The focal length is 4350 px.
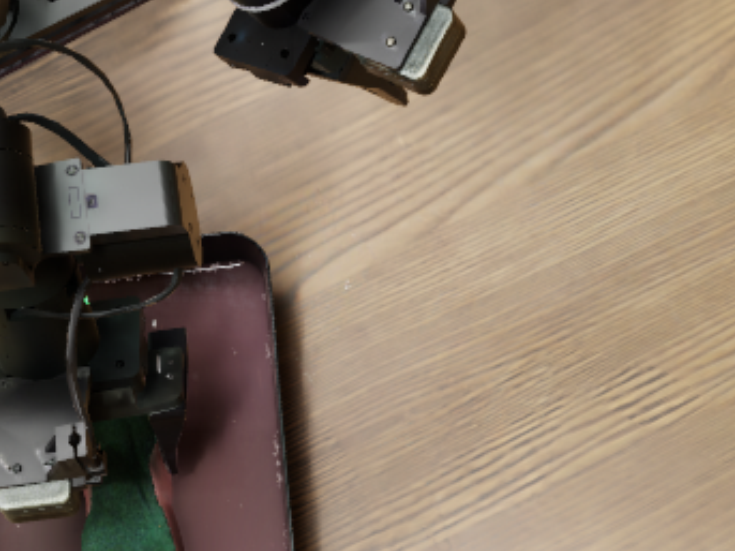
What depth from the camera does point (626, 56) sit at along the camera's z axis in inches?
97.00

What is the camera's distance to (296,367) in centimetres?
244.5

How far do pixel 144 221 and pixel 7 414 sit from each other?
0.142 meters

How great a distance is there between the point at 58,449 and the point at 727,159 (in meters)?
0.430

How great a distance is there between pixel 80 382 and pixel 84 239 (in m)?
0.105

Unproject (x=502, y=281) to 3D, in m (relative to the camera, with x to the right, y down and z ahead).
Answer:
(0.076, 0.004, 2.441)

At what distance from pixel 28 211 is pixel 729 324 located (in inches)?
16.96

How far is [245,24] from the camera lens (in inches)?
87.29

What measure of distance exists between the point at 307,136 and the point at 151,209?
247mm

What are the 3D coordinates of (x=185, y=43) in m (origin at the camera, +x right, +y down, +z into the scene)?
(-0.105, -0.133, 2.503)

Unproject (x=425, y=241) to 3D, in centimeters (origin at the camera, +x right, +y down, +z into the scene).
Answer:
(3.3, -1.9, 245.3)

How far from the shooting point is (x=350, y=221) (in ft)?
8.078

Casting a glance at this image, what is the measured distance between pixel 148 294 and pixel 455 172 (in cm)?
18.7

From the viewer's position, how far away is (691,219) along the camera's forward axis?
2.434 meters

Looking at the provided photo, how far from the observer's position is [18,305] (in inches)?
90.21

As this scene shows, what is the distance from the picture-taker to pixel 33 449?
2299mm

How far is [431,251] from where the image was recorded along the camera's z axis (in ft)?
8.041

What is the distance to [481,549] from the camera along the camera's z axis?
2.403 m
